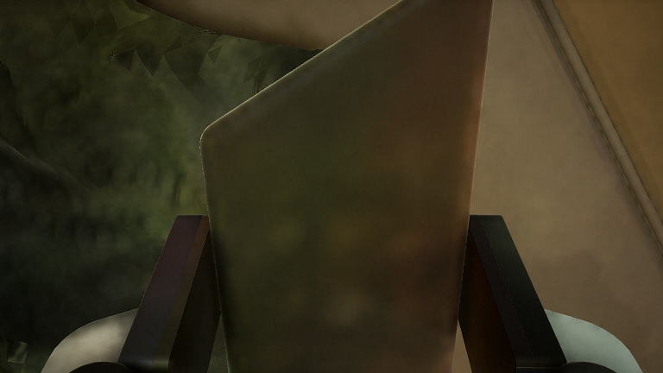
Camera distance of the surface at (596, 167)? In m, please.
0.291
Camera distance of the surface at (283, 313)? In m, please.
0.106
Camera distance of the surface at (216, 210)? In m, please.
0.101
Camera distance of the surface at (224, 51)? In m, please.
0.256
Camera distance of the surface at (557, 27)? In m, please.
0.278
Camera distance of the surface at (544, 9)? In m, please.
0.277
